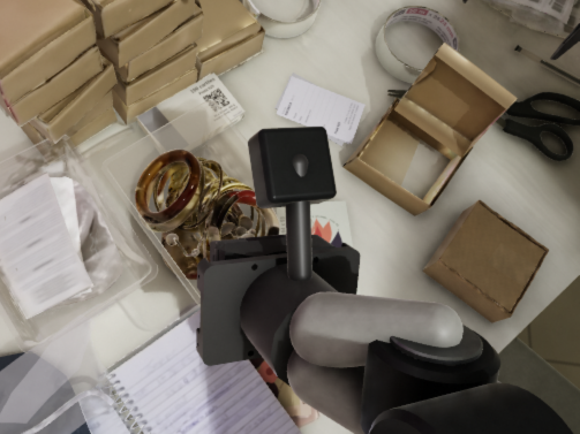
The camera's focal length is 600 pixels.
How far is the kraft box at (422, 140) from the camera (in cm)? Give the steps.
Physical span: about 13.8 cm
Opposite edges: (381, 194), (479, 68)
Span in the image = sqrt((479 - 381)^2 + (194 - 68)^2) = 160 px
Distance = focal length * physical span / span in the image = 600 * 13.8 / 160 = 51.8 cm
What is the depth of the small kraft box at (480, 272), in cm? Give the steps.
Physical span: about 8.3 cm
Opposite edges: (461, 299), (515, 224)
Span in the image = sqrt((515 - 461)^2 + (299 - 224)^2) = 92 px
Distance = focal length * physical span / span in the image = 600 * 8.3 / 92 = 54.1 cm
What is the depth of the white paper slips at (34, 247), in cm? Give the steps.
Physical span: about 10.4 cm
Opposite edges: (8, 194), (62, 302)
Span in the image = sqrt((62 - 8)^2 + (302 - 194)^2) = 121 px
Distance = focal length * physical span / span in the image = 600 * 10.4 / 121 = 51.6 cm
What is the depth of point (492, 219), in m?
0.536
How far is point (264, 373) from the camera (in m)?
0.498
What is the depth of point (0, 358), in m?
0.482
